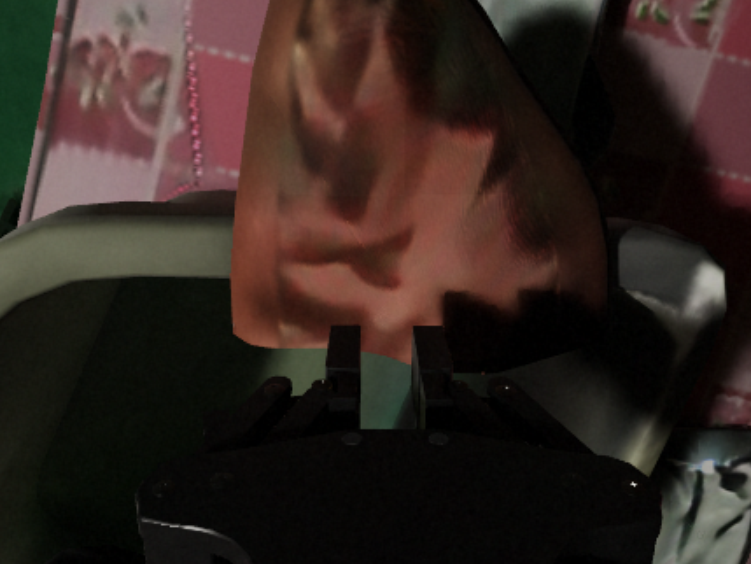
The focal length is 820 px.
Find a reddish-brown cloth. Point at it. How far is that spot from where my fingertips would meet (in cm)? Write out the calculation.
Where the fingertips would meet: at (386, 358), depth ~ 20.5 cm
Reddish-brown cloth: at (357, 44), depth ~ 24.3 cm
Forward = object depth - fingertip depth = 24.3 - 20.5 = 3.8 cm
Right of the fingertips ~ -0.7 cm
Down from the fingertips ~ -8.8 cm
Total distance = sqrt(forward**2 + right**2 + down**2) = sqrt(3.8**2 + (-0.7)**2 + (-8.8)**2) = 9.6 cm
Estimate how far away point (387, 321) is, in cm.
27.1
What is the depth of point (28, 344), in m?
0.366
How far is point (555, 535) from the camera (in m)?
0.129
